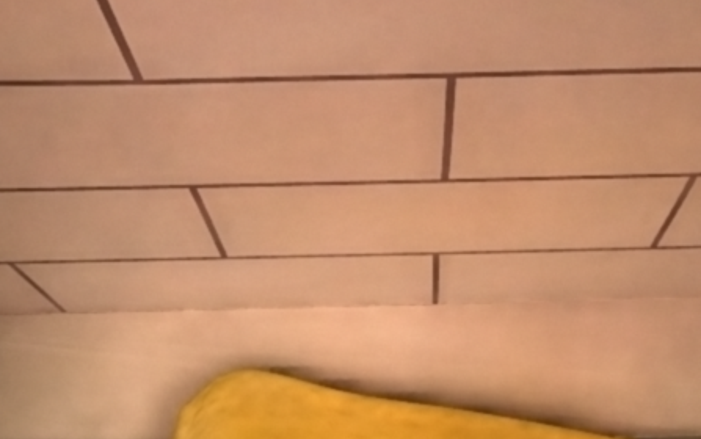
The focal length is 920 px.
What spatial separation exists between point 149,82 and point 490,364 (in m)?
0.127

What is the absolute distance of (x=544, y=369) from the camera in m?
0.235

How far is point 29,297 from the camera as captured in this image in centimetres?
23.7

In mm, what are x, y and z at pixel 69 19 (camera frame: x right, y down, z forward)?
(-40, -29, 131)

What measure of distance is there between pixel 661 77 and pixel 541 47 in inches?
0.88

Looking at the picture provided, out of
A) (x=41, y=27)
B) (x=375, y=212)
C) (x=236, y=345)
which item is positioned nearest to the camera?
(x=41, y=27)

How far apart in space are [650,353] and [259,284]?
0.101 m

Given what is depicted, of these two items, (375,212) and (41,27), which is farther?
(375,212)

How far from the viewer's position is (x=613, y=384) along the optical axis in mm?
232

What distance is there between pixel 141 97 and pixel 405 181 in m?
0.054

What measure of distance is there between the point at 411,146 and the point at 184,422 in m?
0.098

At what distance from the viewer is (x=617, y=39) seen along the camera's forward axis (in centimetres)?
13.5

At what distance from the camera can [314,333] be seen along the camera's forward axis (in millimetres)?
242

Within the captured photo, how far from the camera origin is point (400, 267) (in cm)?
21.9

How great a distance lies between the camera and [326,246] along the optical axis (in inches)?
8.18

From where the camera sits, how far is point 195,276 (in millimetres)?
224

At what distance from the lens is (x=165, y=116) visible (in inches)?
6.14

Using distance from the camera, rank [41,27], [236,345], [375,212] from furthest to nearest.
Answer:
[236,345] > [375,212] > [41,27]

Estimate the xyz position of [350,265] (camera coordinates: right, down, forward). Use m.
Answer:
(0.000, 0.011, 0.218)

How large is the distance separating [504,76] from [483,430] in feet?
0.340

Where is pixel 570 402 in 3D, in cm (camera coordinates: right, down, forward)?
(5.5, 4.6, 23.1)
